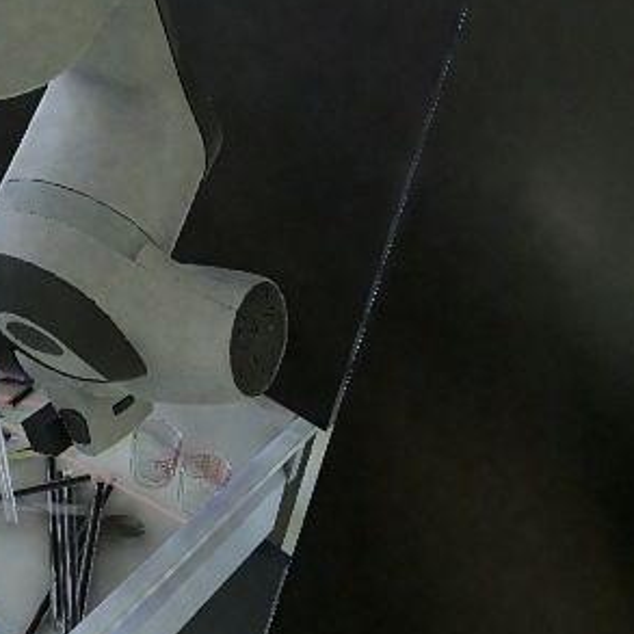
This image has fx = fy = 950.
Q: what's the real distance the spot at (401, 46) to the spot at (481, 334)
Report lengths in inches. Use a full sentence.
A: distance from the spot at (401, 46) to the spot at (481, 334) is roughly 7.5 in
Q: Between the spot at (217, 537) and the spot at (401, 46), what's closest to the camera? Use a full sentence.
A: In the comparison between the spot at (217, 537) and the spot at (401, 46), the closer to the camera is the spot at (401, 46).
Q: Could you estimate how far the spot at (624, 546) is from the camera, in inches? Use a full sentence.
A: Along the camera's viewing axis, the spot at (624, 546) is 25.9 in out.
